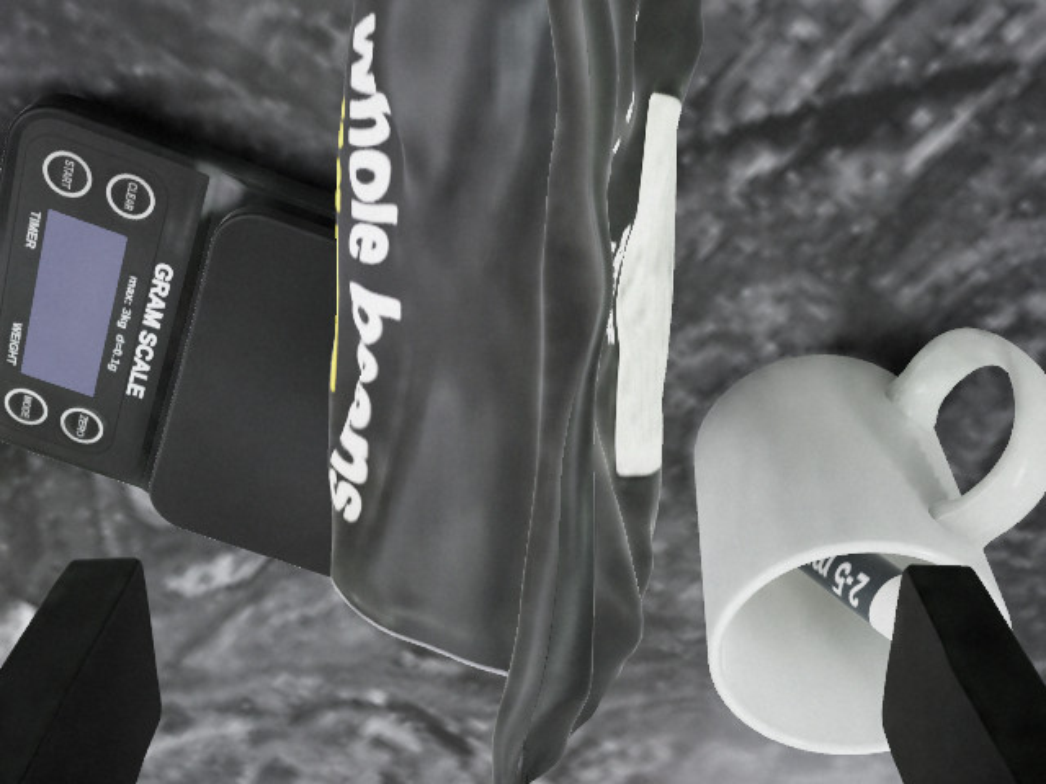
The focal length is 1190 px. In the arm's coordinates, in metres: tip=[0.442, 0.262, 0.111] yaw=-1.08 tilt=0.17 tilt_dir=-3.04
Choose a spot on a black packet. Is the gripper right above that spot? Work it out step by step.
Black packet: at (531, 572)
Spot straight below the gripper: (541, 369)
Offset right in the picture ≈ 0.000 m
Offset up in the picture ≈ -0.013 m
Picture right, in the arm's axes = (cos(yaw), sin(yaw)) = (cos(-1.08), sin(-1.08)) = (0.471, -0.882)
Picture up, in the arm's axes = (-sin(yaw), cos(yaw)) = (0.882, 0.471)
Move = offset right × picture right + offset up × picture up = 0.000 × (0.471, -0.882) + (-0.013) × (0.882, 0.471) = (-0.011, -0.006) m
New position = tip + move = (0.442, 0.262) + (-0.011, -0.006) = (0.431, 0.256) m
Distance to move = √((-0.011)² + (-0.006)²) = 0.013 m
Lined up (within 0.02 m)? 0.013 < 0.02, so yes
